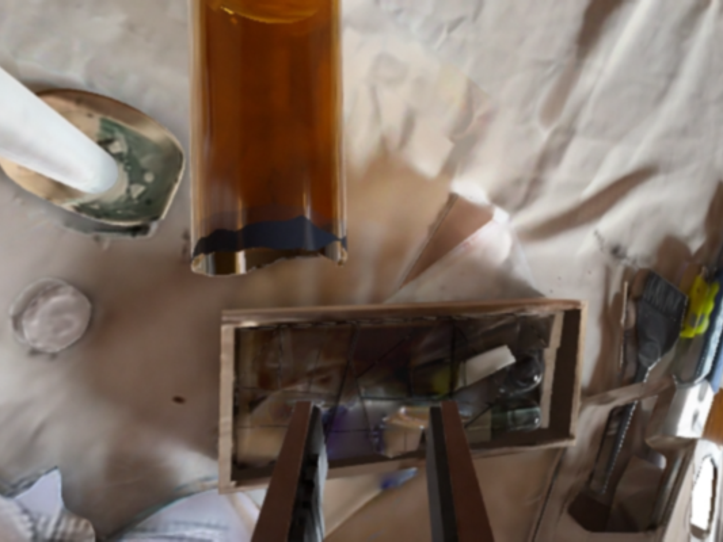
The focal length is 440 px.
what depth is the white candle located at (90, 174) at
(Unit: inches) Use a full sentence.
The camera is separated from the white candle located at (90, 174) by 7.8 in.

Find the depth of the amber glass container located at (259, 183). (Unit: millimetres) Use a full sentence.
In this image, the depth of the amber glass container located at (259, 183) is roughly 188 mm.

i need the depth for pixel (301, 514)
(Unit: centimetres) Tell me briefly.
The z-distance from the camera to pixel (301, 514) is 9.3 cm.

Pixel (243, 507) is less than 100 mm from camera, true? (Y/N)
N.

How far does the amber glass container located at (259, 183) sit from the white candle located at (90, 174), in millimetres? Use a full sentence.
Going straight from the white candle located at (90, 174) to the amber glass container located at (259, 183) covers 77 mm.

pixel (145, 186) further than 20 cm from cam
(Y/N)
Y.

